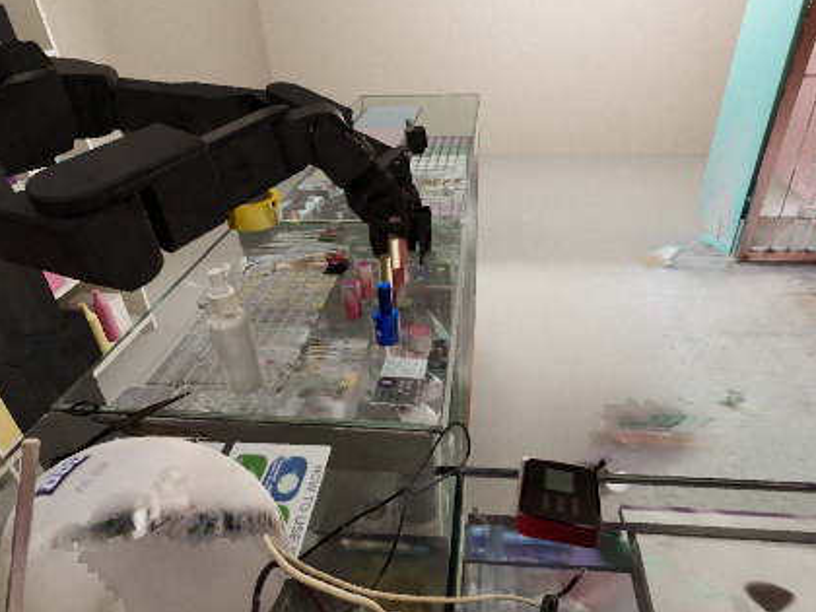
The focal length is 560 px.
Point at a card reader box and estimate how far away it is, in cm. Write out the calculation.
Position in the image: (558, 508)
Edge pixels: (517, 495), (599, 509)
Apparent size = sqrt((599 - 517)**2 + (509 - 495)**2) = 83 px
True size ~ 6.9 cm
Depth = focal length * true size / apparent size = 560 * 6.9 / 83 = 46.6 cm
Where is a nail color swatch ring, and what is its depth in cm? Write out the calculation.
Position in the image: (329, 259)
Edge pixels: (273, 263), (349, 263)
Apparent size = 349 - 273 = 76 px
True size ~ 12.3 cm
Depth = focal length * true size / apparent size = 560 * 12.3 / 76 = 90.6 cm
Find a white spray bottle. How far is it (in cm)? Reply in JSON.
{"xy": [241, 337], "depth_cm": 60.9}
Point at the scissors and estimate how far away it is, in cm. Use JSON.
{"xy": [129, 426], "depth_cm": 61.0}
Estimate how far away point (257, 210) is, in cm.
102.8
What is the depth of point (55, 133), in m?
0.88
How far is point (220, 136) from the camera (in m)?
0.63
